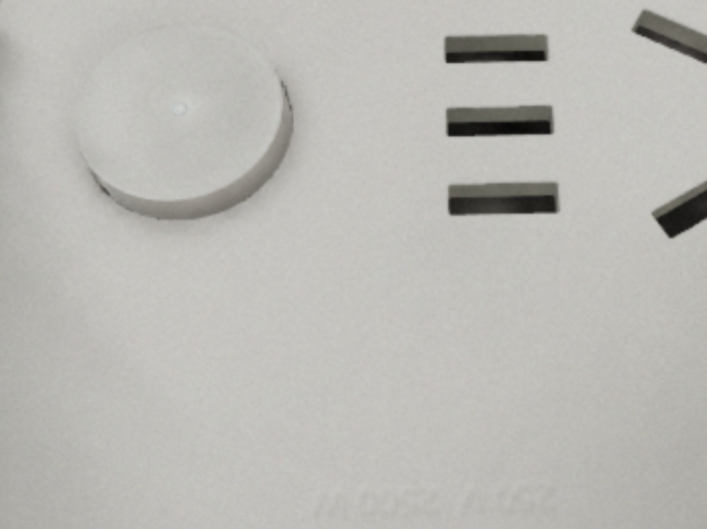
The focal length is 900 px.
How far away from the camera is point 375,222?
63 millimetres

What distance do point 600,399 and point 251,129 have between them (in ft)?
0.10

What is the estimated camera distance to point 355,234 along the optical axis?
0.207 ft

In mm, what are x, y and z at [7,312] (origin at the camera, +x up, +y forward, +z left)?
(-3, 64, 23)

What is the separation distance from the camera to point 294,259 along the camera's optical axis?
63 mm

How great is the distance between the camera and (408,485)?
5.6 centimetres

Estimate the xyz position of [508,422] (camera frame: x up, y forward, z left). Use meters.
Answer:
(-0.010, 0.057, -0.010)

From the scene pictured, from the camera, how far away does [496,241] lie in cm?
6.2

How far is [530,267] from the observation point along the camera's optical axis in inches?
2.39

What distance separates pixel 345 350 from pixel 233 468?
1.0 centimetres

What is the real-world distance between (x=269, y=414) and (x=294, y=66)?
0.087 feet

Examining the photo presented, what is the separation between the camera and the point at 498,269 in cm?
6.1

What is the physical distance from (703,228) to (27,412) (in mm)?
47

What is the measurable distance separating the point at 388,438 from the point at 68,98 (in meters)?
0.04

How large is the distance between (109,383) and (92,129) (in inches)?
0.71

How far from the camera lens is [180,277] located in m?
0.06

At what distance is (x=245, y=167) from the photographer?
63mm

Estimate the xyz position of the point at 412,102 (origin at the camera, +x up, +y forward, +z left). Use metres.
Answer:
(0.012, 0.067, -0.005)
